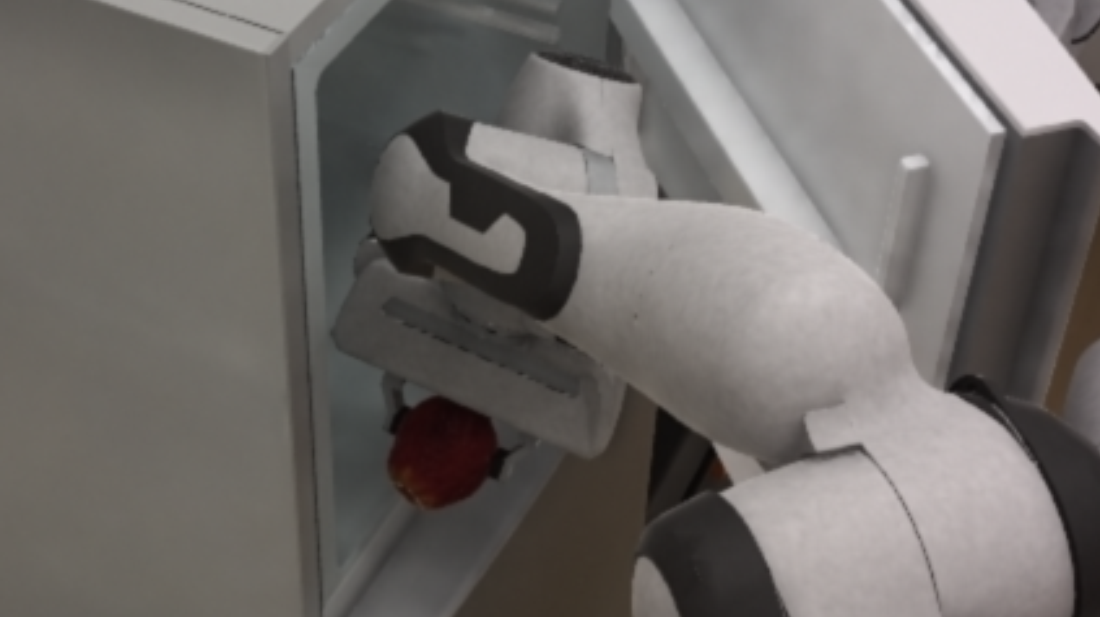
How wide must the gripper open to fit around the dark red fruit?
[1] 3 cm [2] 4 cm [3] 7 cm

3

